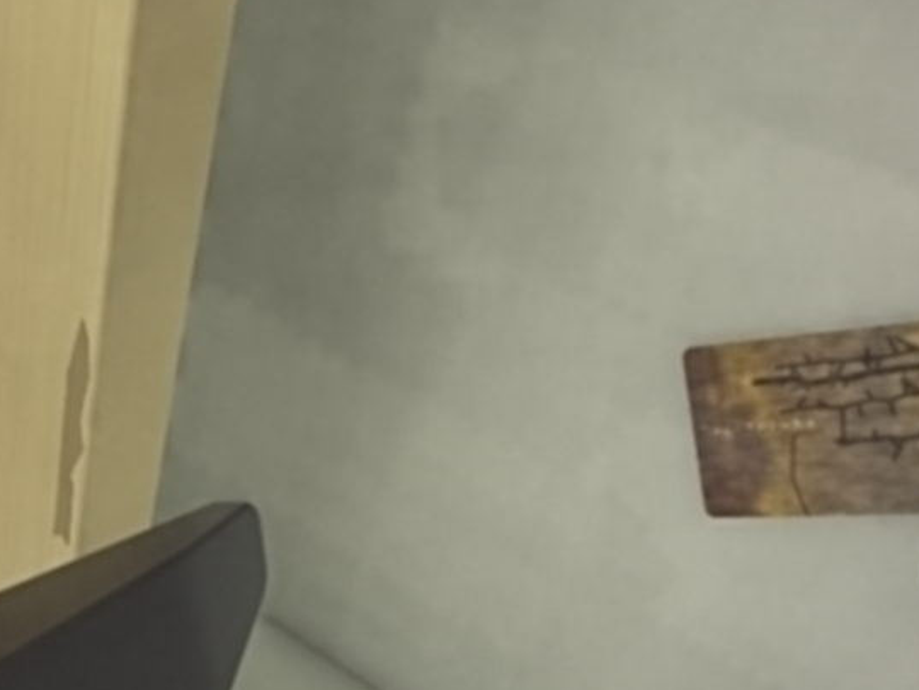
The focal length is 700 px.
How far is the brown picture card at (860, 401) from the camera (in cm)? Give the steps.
Actual span ≈ 5.4 cm
Endpoints: (858, 327), (864, 515)
Apparent span = sqrt((864 - 858)^2 + (515 - 327)^2) = 188 px
Distance from the camera = focal length * actual span / apparent span = 700 * 5.4 / 188 = 20.1 cm
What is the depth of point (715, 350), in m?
0.198
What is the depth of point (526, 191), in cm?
20.7
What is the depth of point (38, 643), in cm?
4.3
